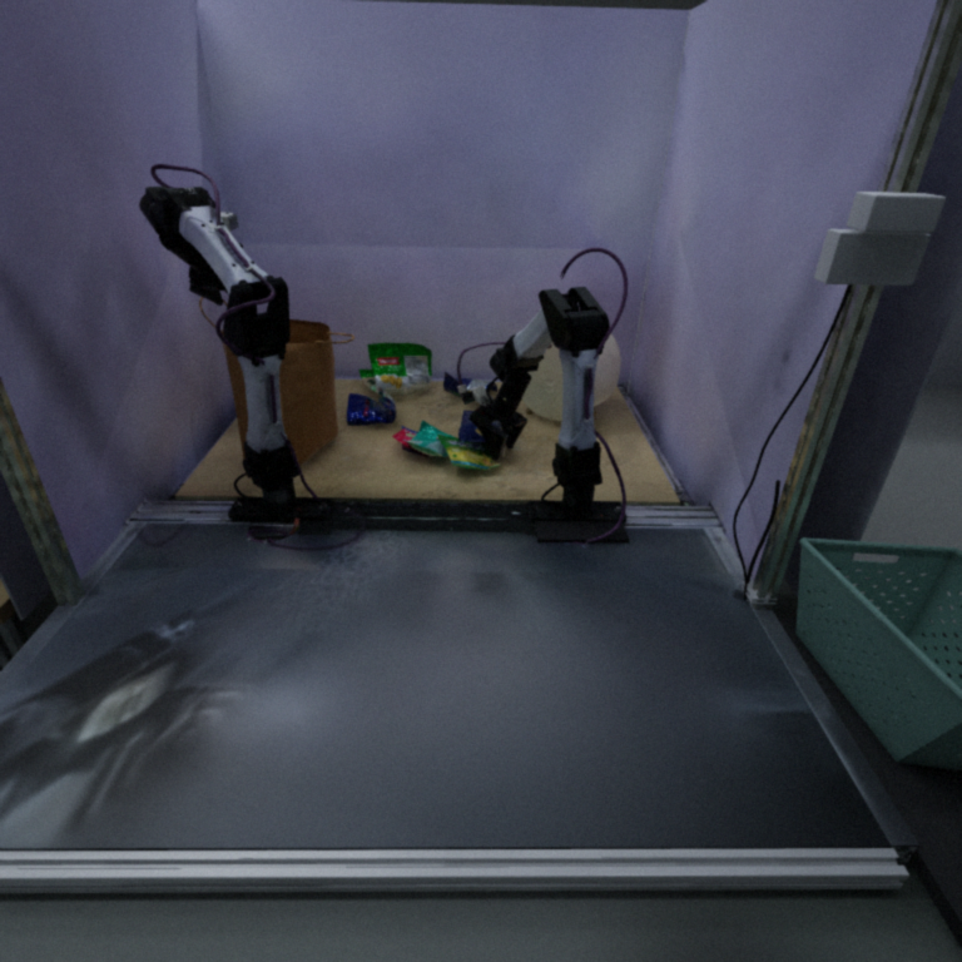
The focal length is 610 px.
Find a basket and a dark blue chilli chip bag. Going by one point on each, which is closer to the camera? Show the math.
Basket: at (913, 715), depth: about 75.5 cm
Dark blue chilli chip bag: at (358, 403), depth: about 165.4 cm
Comparison: 75.5 < 165.4
Closer: basket
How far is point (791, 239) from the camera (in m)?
1.003
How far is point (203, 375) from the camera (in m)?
1.559
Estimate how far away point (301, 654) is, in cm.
91.9
